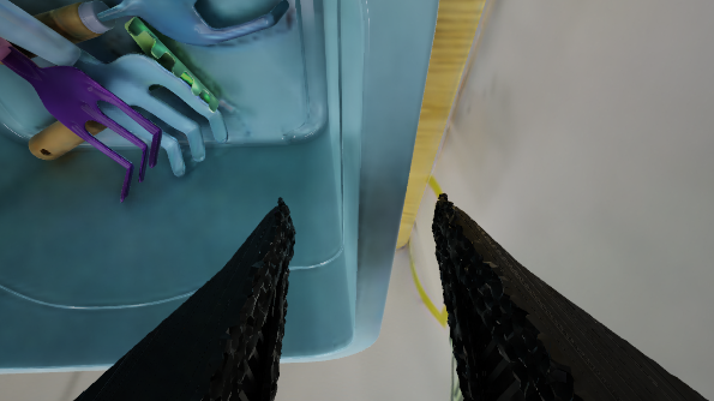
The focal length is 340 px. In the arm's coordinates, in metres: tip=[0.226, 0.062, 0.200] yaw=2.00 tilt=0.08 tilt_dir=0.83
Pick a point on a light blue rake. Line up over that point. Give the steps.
Light blue rake: pixel (0, 18)
Going straight down, the gripper lands at: (346, 15)
Error right in the image ≈ -0.184 m
Error up in the image ≈ 0.019 m
Image right, in the arm's axes = (cos(yaw), sin(yaw)) = (cos(2.00), sin(2.00)) = (-0.416, 0.909)
Image up, in the arm's axes = (-sin(yaw), cos(yaw)) = (-0.909, -0.416)
Move = error right × image right + error up × image up = -0.184 × (-0.416, 0.909) + 0.019 × (-0.909, -0.416) = (0.059, -0.175) m
Goal = tip + move = (0.226, 0.062) + (0.059, -0.175) = (0.285, -0.113) m
Distance to move = √(0.059² + (-0.175)²) = 0.185 m
Already lined up (within 0.02 m)? 0.185 ≥ 0.02, so no
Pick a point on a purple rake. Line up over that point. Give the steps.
Purple rake: pixel (71, 89)
Going straight down, the gripper lands at: (346, 15)
Error right in the image ≈ -0.177 m
Error up in the image ≈ -0.028 m
Image right, in the arm's axes = (cos(yaw), sin(yaw)) = (cos(2.00), sin(2.00)) = (-0.416, 0.909)
Image up, in the arm's axes = (-sin(yaw), cos(yaw)) = (-0.909, -0.416)
Move = error right × image right + error up × image up = -0.177 × (-0.416, 0.909) + (-0.028) × (-0.909, -0.416) = (0.099, -0.149) m
Goal = tip + move = (0.226, 0.062) + (0.099, -0.149) = (0.325, -0.087) m
Distance to move = √(0.099² + (-0.149)²) = 0.179 m
Already lined up (within 0.02 m)? 0.179 ≥ 0.02, so no
